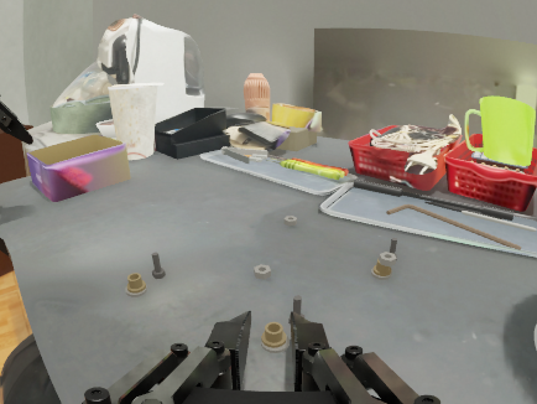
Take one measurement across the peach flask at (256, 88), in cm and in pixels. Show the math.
Physical size ~ 8.4 cm
Opposite edges: (256, 73), (256, 112)
Size in the image = 112 - 73 = 39 px
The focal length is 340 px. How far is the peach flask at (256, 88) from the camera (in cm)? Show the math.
Distance from the camera = focal length * physical size / size in the image = 340 * 8.4 / 39 = 73.2 cm
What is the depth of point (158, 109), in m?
0.710
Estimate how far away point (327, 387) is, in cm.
8.8
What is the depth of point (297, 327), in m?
0.136
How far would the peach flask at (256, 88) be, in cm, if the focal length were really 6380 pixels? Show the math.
Distance from the camera = focal length * physical size / size in the image = 6380 * 8.4 / 39 = 1374.2 cm
